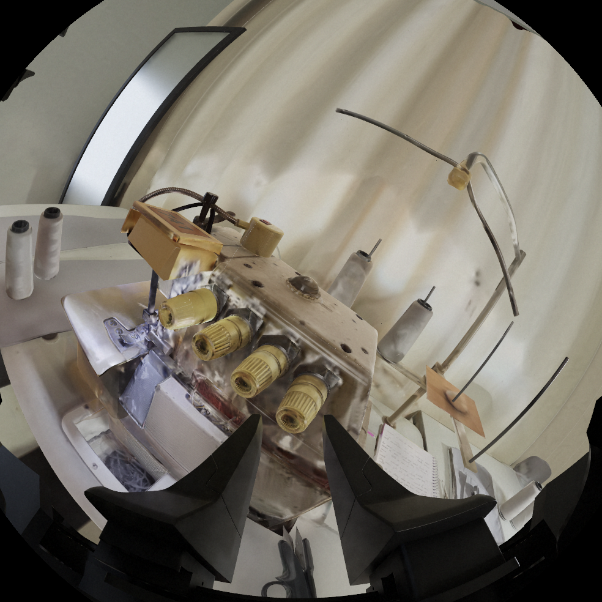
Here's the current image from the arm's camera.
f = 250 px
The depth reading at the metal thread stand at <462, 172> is 16.0 centimeters.
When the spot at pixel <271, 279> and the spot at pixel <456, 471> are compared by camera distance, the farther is the spot at pixel <456, 471>.
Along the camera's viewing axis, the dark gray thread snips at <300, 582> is 12.5 centimeters out.
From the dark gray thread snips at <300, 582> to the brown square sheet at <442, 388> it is 32.1 centimeters.
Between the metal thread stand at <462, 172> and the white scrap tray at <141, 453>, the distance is 41.9 centimeters.
